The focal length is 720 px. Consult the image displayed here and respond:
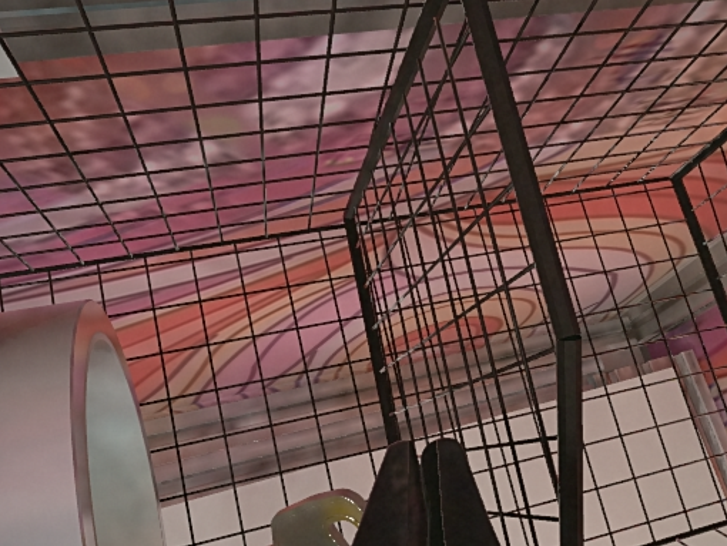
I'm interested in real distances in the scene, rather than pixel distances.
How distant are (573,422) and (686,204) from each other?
173 mm

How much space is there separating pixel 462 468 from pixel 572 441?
0.021m

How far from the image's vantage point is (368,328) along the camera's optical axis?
8.15 inches

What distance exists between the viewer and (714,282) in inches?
9.21

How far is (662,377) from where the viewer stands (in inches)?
20.08

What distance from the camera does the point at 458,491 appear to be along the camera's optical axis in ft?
0.272

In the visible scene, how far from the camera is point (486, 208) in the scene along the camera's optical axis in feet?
0.382

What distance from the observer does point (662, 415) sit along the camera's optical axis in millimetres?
498

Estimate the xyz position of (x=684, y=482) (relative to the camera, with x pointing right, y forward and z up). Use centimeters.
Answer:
(22.5, 48.0, -14.7)

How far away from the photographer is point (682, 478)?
0.481 meters

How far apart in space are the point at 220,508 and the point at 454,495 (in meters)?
0.382

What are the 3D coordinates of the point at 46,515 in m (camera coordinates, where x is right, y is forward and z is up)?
(-0.043, 0.099, -0.033)

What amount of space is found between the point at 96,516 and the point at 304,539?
3.29 inches

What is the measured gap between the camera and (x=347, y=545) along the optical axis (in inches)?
4.45

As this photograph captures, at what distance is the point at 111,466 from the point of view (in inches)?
6.97

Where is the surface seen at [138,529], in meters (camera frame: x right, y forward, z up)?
(-0.055, 0.177, -0.064)
